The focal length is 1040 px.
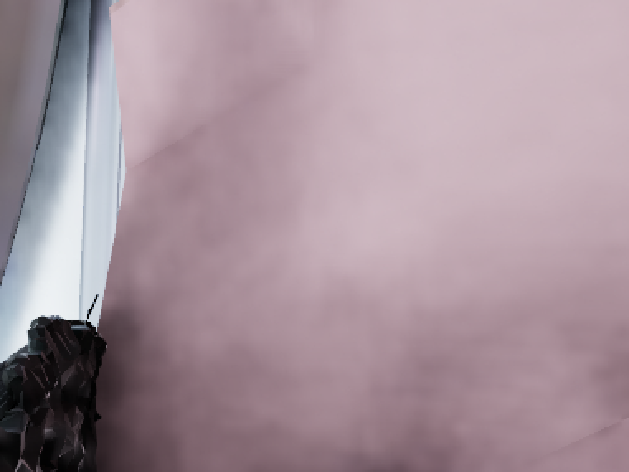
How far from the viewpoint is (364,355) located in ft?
0.314

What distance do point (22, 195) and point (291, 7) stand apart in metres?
0.134

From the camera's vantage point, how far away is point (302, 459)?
99mm

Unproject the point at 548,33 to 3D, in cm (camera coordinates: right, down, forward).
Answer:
(1.8, -1.6, 8.1)

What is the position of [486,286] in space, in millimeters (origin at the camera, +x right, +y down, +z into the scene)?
(15, 4, 93)

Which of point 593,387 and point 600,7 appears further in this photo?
point 593,387

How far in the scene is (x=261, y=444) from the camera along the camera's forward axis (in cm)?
9.7

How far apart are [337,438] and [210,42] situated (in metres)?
0.038

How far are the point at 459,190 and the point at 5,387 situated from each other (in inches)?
1.52

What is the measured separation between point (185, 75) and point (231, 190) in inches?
0.43

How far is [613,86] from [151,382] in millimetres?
49

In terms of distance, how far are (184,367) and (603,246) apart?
39mm

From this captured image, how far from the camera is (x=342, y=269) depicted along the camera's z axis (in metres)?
0.091

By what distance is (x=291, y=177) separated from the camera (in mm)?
90

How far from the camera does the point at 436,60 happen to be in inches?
3.27

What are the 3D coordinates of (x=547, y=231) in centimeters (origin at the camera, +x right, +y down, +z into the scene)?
(2.0, 0.0, 9.0)

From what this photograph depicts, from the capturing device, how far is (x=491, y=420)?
3.97 inches

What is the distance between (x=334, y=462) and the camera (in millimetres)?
99

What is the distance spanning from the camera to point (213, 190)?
0.094 metres
